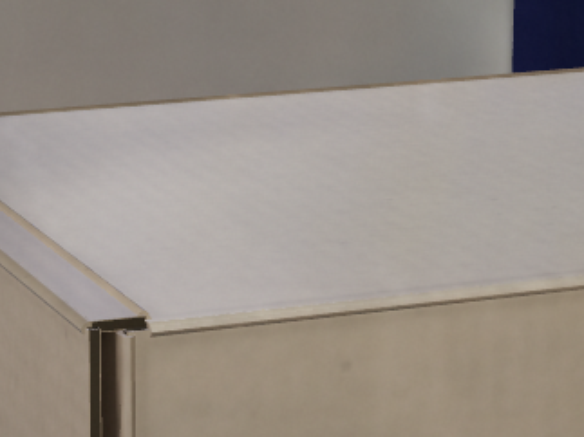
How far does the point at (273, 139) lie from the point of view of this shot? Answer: 43.9 cm
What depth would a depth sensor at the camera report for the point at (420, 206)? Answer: 39.9 cm
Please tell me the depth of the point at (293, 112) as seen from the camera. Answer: 45.7 cm
